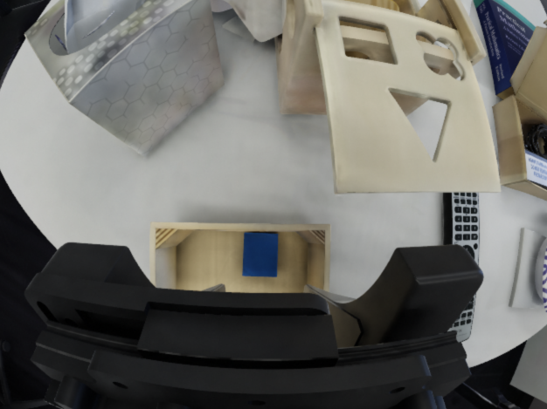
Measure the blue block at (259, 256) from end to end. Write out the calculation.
Actual size ~ 3.7 cm
Edges: (259, 276), (261, 232)
Apparent size = sqrt((261 - 259)**2 + (276 - 232)**2) = 44 px
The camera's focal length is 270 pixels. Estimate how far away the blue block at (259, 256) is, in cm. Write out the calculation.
Depth = focal length * actual size / apparent size = 270 * 3.7 / 44 = 22.7 cm
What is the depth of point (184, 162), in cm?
25.3
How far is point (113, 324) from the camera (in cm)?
4.4
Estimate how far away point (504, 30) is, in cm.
25.8
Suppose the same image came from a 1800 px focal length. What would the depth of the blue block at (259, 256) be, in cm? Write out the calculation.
Depth = focal length * actual size / apparent size = 1800 * 3.7 / 44 = 151.4 cm
